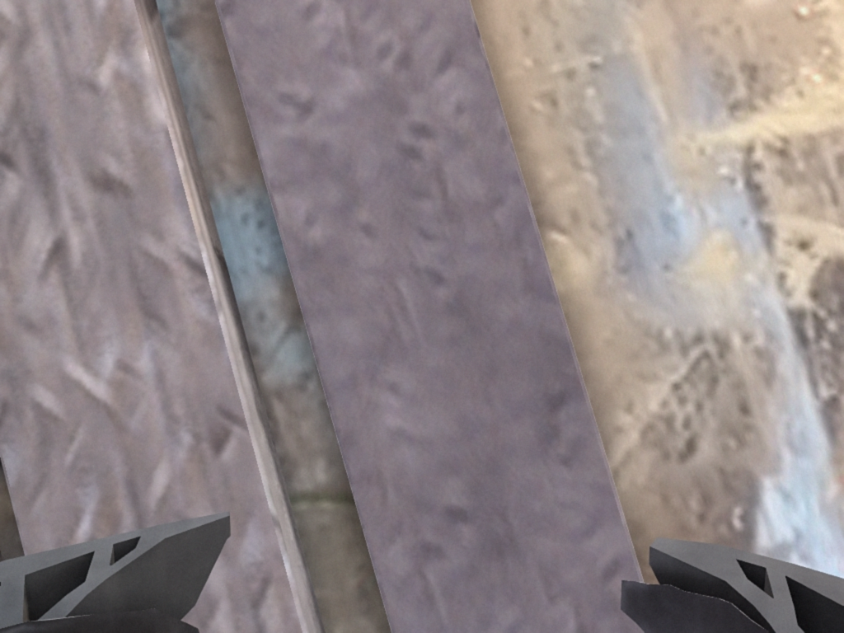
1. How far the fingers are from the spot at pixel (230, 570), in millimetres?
84 millimeters
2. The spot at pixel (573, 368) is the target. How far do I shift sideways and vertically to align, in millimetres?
38 millimeters to the right, 21 millimeters up
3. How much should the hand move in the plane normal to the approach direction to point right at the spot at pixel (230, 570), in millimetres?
56 millimeters to the left, 33 millimeters down
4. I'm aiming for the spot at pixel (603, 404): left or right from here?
right
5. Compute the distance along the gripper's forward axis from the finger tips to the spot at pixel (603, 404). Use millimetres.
85 millimeters
